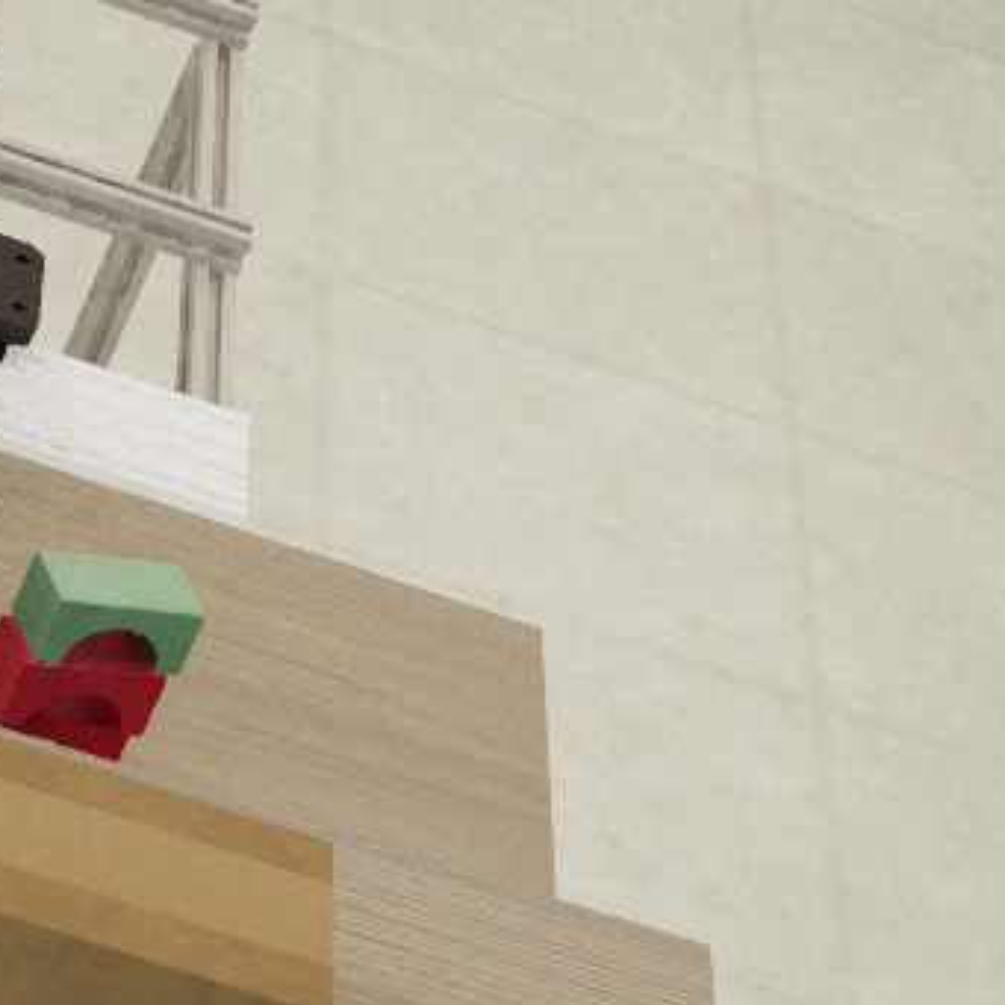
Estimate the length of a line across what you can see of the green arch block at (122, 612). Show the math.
Actual size ≈ 7.1 cm
Edge pixels: (12, 602), (203, 621)
Size in pixels = √((203 - 12)² + (621 - 602)²) = 192 px
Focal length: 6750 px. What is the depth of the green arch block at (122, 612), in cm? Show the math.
Depth = focal length · actual size / size in pixels = 6750 · 7.1 / 192 = 249.6 cm
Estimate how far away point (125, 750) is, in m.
2.575
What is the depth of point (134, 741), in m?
2.583
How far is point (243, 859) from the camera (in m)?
2.183
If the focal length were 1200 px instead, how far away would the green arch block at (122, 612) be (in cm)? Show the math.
Depth = focal length · actual size / size in pixels = 1200 · 7.1 / 192 = 44.4 cm
